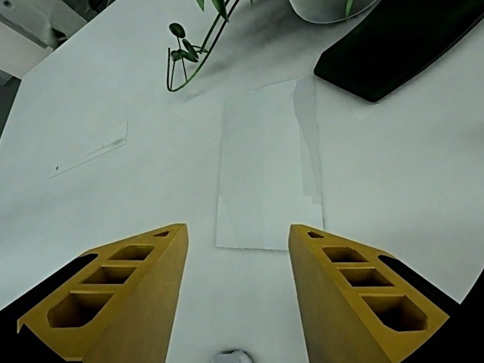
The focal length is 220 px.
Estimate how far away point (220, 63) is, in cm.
41.9
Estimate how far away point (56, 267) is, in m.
0.450
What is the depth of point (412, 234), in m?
0.213
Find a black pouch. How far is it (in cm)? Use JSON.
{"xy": [413, 33], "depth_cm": 23.4}
